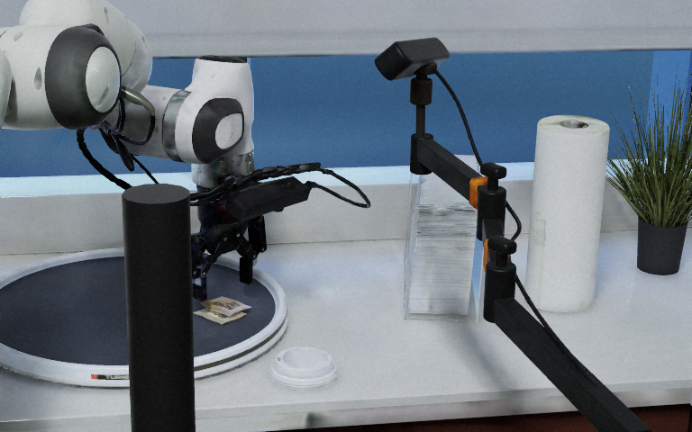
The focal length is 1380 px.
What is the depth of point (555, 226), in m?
2.05
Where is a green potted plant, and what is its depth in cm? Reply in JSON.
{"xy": [666, 229], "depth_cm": 221.5}
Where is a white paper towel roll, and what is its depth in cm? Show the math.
Location: (576, 251)
Opposite edges: (558, 312), (574, 115)
Size in the image = sqrt((574 - 558)^2 + (312 - 115)^2) = 198 px
Real size: about 29.8 cm
Depth = focal length * real size / size in the image = 1380 * 29.8 / 198 = 207.7 cm
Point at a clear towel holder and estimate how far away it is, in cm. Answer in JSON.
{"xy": [436, 251], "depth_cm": 201.0}
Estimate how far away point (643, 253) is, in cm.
225.0
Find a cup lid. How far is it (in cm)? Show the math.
Location: (298, 368)
Opposite edges: (270, 365), (336, 365)
Size in the image = 336 - 270 = 66 px
Real size: about 8.9 cm
Depth = focal length * real size / size in the image = 1380 * 8.9 / 66 = 186.1 cm
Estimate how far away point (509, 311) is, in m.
1.22
